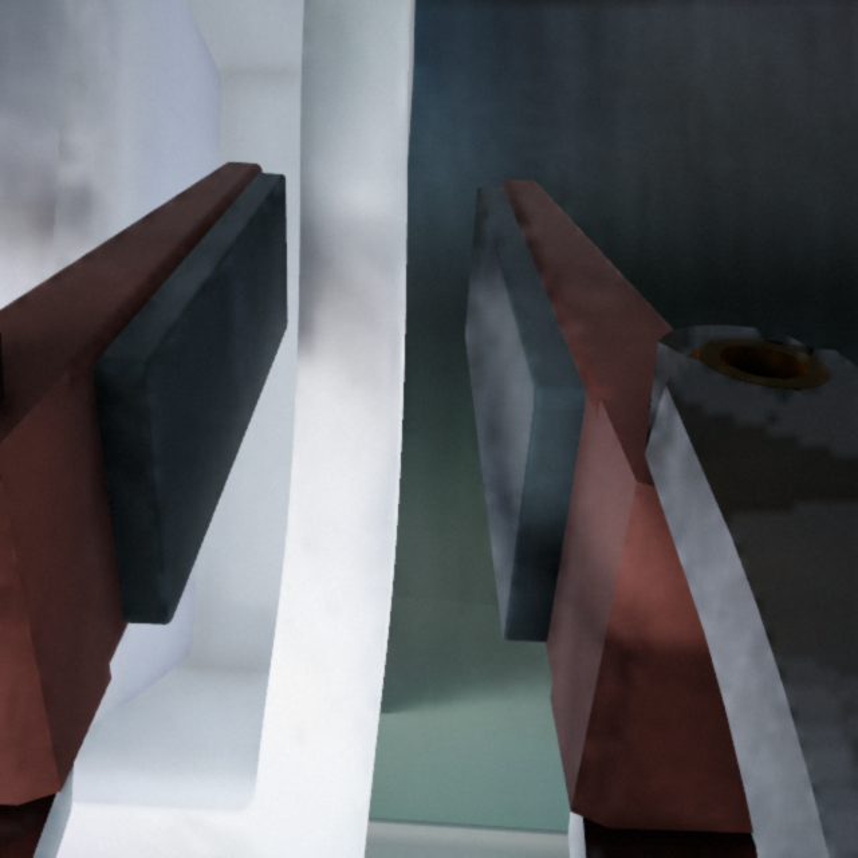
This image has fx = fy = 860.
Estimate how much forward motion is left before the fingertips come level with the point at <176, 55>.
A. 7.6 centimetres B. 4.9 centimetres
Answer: A
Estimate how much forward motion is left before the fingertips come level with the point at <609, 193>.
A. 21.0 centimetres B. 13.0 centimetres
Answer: B
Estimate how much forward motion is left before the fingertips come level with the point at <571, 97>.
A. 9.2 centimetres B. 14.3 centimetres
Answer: B
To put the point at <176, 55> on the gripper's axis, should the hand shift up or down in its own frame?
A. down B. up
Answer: B
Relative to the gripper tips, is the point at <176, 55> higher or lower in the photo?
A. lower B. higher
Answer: B
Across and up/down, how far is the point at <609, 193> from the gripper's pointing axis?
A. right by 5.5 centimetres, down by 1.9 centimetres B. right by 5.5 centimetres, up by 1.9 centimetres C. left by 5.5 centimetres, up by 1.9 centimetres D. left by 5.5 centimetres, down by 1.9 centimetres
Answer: A
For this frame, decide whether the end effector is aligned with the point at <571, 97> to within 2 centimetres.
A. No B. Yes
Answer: A
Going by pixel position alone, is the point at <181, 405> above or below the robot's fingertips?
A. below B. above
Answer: A
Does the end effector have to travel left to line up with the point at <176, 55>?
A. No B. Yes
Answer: B
